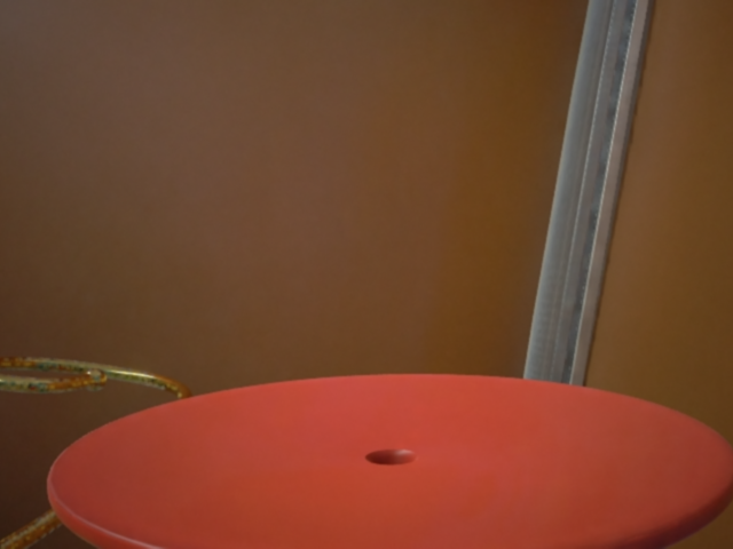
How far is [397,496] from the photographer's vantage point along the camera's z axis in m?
0.073

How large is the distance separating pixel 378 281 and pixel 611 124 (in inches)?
9.45

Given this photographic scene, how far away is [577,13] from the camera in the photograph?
675mm

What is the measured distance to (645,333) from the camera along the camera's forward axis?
574 mm

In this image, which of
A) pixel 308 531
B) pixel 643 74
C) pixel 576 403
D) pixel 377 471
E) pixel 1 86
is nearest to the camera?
pixel 308 531

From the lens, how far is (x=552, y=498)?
0.227 feet

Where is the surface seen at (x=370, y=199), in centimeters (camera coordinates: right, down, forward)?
(0.3, -6.3, 64.0)

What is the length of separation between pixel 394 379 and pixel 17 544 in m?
0.077

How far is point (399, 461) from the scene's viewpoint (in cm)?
9.3

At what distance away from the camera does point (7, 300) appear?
60.2 cm

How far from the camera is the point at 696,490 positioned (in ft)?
0.220

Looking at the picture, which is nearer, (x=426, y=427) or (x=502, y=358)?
(x=426, y=427)

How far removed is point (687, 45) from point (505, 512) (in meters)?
0.606

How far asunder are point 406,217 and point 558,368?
181mm

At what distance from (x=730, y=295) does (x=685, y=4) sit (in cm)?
25.6

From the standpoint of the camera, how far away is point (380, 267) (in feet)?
2.116

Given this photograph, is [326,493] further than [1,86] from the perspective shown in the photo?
No

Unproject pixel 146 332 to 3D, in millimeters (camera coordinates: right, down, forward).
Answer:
(-178, 47, 617)

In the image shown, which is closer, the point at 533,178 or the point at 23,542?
the point at 23,542

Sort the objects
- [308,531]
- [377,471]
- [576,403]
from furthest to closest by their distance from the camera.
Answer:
[576,403]
[377,471]
[308,531]

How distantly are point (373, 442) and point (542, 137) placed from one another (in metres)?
0.613

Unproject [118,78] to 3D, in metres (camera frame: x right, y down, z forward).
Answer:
(-0.195, -0.155, 0.603)

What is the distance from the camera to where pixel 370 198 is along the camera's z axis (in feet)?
2.098
